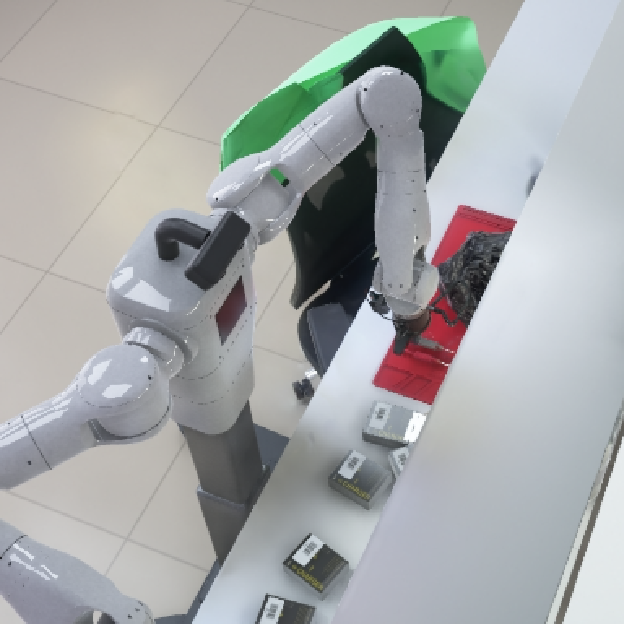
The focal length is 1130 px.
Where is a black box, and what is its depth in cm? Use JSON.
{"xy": [312, 571], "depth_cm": 193.8}
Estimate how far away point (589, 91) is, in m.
1.986
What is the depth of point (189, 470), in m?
3.038
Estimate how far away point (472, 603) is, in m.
1.432
